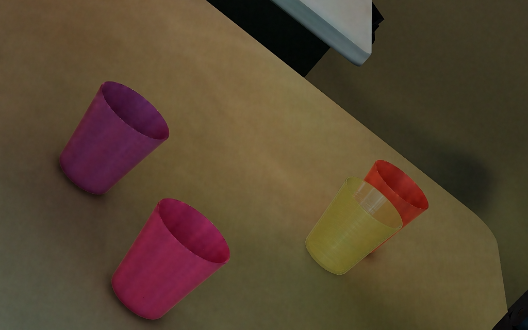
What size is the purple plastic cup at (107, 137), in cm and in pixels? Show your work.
Actual span ≈ 10.4 cm
Edge pixels: (68, 177), (146, 99)
Span in pixels = √((146 − 68)² + (177 − 99)²) = 110 px
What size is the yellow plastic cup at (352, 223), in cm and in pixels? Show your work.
Actual span ≈ 10.4 cm
Edge pixels: (315, 261), (382, 194)
Span in pixels = √((382 − 315)² + (261 − 194)²) = 95 px
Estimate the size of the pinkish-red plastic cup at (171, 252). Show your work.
Actual span ≈ 10.4 cm
Edge pixels: (122, 302), (206, 218)
Span in pixels = √((206 − 122)² + (302 − 218)²) = 119 px
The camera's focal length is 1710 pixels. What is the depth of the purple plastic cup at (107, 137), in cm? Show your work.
Depth = focal length × actual span / span in pixels = 1710 × 10.4 / 110 = 161.7 cm
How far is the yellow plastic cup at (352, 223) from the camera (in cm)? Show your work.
Depth = focal length × actual span / span in pixels = 1710 × 10.4 / 95 = 187.2 cm
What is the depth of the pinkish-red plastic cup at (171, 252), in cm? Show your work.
Depth = focal length × actual span / span in pixels = 1710 × 10.4 / 119 = 149.4 cm
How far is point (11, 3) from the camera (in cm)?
174.9
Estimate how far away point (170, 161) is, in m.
1.715
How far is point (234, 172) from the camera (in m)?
1.803
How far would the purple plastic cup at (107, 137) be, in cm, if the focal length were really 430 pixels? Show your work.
Depth = focal length × actual span / span in pixels = 430 × 10.4 / 110 = 40.7 cm
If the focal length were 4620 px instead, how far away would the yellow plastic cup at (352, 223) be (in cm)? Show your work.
Depth = focal length × actual span / span in pixels = 4620 × 10.4 / 95 = 505.8 cm
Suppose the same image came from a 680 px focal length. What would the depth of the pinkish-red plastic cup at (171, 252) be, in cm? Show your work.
Depth = focal length × actual span / span in pixels = 680 × 10.4 / 119 = 59.4 cm
